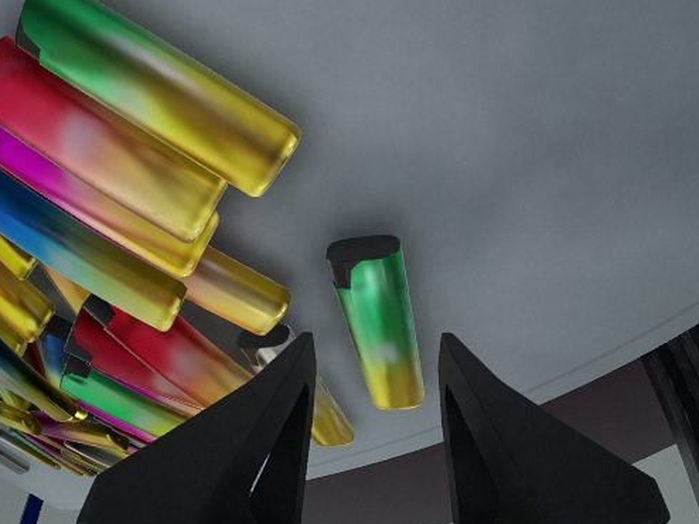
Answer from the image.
### How far does the camera sit from the red-gold lighter at (21, 313)? Use cm. Roughly is fine. Say it as you would aloud.
Thirteen centimetres

### How far does the camera sit from pixel (92, 27)? Use cm. Roughly is fine. Say it as you would aloud.
Seven centimetres

### How far does the camera sit from pixel (164, 257)? Use cm. Roughly is fine. Say it as you would aloud.
Ten centimetres

### How far does the camera sit from pixel (188, 291)? Use cm. Roughly is fine. Say it as you would aloud.
Twelve centimetres

### How far does the camera sit from pixel (654, 364)? Use cm. Roughly is fine. Say it as you would aloud.
Forty-one centimetres

### How far does the camera sit from pixel (12, 109)? Use cm. Roughly is fine. Say it as you would aloud.
Seven centimetres

### I need the actual distance from pixel (12, 109) to the red-gold lighter at (21, 313), not the on-screen one. Use cm. Roughly is fine. Say it as you would aloud.
Nine centimetres

### Find which of pixel (113, 53) and pixel (137, 288) lies farther from the camera.
Pixel (137, 288)

